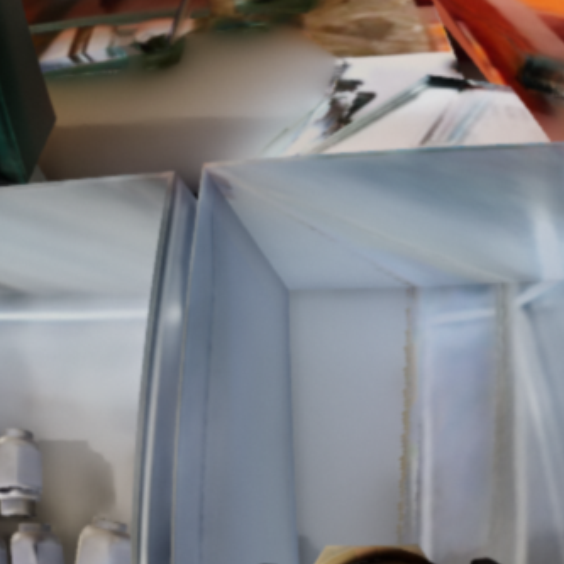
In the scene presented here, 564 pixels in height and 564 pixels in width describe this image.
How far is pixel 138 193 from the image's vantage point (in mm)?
190

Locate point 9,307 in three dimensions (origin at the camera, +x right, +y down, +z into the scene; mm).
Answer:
(-168, 19, 305)

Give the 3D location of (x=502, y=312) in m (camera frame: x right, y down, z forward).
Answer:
(0.119, 0.019, 0.277)

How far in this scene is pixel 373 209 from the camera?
20.1 centimetres

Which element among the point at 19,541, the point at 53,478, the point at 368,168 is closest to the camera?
the point at 368,168

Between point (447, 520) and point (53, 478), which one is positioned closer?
point (447, 520)

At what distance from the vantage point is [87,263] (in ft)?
0.840

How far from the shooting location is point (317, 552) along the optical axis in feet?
0.752

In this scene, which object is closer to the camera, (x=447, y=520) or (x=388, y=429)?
(x=447, y=520)

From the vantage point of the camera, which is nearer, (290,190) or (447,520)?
(290,190)

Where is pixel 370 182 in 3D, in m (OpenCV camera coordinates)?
(0.030, -0.034, 0.179)

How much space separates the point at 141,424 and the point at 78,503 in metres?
0.137

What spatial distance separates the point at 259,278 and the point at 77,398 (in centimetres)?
12.6

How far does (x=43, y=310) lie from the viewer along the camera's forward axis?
30.2cm

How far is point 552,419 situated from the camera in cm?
24.6

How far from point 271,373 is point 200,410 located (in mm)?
82

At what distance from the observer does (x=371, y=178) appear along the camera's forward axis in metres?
0.177

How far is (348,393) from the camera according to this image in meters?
0.265

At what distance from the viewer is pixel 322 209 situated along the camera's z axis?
0.203 m

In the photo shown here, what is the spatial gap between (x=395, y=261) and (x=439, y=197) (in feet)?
0.231

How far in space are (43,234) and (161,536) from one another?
139mm

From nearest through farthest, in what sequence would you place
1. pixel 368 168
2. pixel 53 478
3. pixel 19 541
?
pixel 368 168
pixel 19 541
pixel 53 478

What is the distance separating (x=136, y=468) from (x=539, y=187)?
161mm
